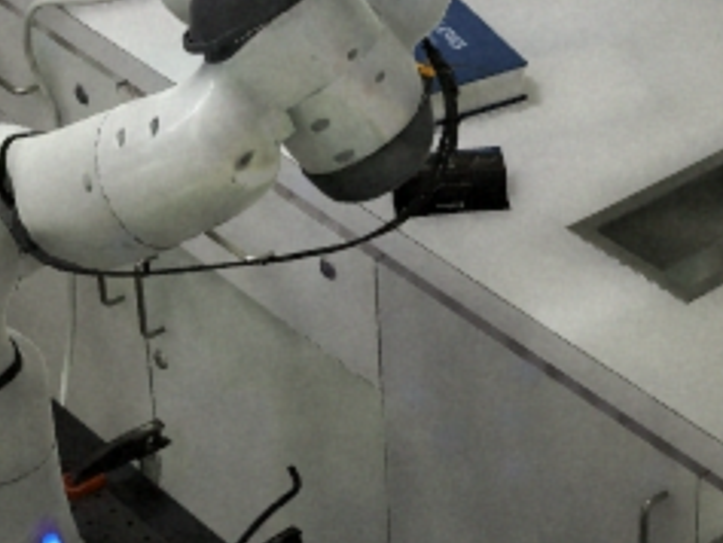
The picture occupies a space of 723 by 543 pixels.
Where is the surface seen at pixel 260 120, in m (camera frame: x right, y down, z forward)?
(-0.071, -0.106, 1.866)

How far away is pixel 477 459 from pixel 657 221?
28.6 centimetres

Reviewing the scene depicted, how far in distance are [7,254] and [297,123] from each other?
263 mm

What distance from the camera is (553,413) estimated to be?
2.405 meters

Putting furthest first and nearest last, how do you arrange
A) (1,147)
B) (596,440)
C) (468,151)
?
1. (468,151)
2. (596,440)
3. (1,147)

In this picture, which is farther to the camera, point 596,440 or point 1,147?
point 596,440

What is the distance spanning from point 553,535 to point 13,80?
936 mm

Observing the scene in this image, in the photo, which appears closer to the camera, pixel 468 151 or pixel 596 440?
pixel 596 440

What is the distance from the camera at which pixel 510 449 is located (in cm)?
248.9

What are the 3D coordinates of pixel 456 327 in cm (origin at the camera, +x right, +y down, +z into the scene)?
(8.8, 5.3, 248.3)

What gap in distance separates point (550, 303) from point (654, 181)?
0.226 m

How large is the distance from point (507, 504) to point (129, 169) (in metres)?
0.791

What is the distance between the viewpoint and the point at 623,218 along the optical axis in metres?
2.507

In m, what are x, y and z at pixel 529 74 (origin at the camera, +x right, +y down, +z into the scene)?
(0.173, -0.203, 2.727)

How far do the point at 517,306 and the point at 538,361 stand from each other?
0.186 feet

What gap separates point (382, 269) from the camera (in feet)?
8.364

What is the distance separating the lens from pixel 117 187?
1.872 metres

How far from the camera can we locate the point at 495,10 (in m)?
2.842

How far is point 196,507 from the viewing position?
10.198 feet

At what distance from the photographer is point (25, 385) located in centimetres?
206.8

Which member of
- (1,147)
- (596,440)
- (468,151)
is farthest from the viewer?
(468,151)

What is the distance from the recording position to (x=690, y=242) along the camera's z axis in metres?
2.590
